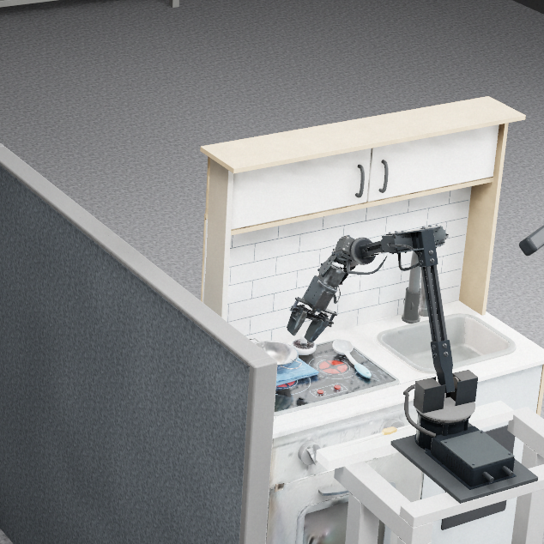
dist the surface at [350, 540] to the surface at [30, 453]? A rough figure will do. around 0.9 m
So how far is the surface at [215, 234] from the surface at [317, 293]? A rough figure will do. around 0.2 m
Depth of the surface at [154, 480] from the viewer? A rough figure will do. around 3.3 m
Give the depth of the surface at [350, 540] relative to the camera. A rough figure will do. around 3.2 m
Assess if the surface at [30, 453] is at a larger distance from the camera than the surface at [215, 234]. yes
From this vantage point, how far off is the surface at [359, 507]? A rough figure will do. around 3.1 m
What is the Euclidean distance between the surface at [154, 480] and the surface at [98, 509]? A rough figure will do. around 0.3 m
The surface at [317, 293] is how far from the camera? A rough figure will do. around 3.4 m
